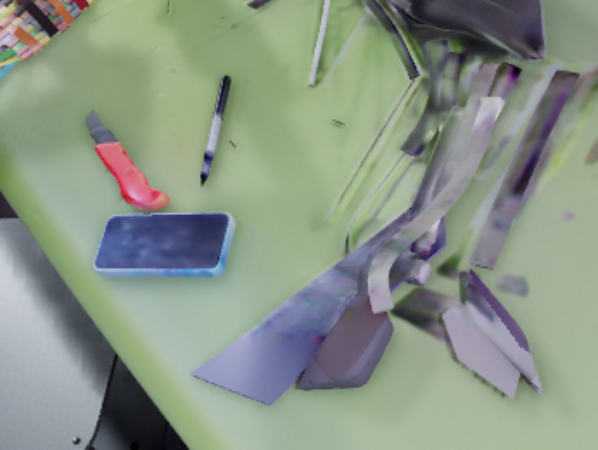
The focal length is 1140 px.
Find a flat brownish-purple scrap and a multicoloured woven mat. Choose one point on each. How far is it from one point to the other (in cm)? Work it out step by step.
Flat brownish-purple scrap: at (360, 329), depth ≈ 105.0 cm
Multicoloured woven mat: at (28, 19), depth ≈ 154.2 cm
Offset in the image plane ≈ 53.0 cm
Depth offset = 154.2 − 105.0 = 49.2 cm
Total distance = √(offset in the image plane² + depth offset²) = √(53.0² + 49.2²) = 72.3 cm
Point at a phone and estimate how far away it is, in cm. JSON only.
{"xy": [161, 243], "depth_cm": 121.6}
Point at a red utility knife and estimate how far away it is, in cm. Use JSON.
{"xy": [152, 198], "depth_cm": 125.4}
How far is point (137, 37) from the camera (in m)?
1.440
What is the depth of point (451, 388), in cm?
101.2
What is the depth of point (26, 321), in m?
1.803
